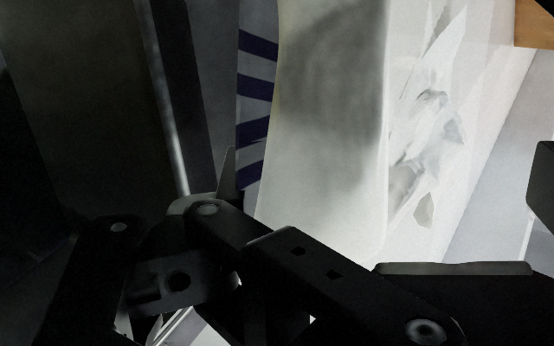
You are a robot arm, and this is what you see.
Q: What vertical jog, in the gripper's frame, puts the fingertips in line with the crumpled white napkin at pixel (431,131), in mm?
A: 80 down
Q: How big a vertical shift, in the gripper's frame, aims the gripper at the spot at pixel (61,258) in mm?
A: 64 down
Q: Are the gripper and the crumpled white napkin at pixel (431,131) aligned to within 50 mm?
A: no
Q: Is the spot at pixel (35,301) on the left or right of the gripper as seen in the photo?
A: left
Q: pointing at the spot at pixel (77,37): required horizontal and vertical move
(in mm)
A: 100 to the left and 36 up
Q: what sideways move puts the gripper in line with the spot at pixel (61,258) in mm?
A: 131 to the left
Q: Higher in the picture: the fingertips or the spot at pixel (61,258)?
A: the fingertips
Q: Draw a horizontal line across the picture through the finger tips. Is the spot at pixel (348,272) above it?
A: no
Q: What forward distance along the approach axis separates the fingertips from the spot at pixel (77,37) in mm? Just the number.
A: 12
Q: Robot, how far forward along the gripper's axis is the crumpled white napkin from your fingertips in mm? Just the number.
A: 230
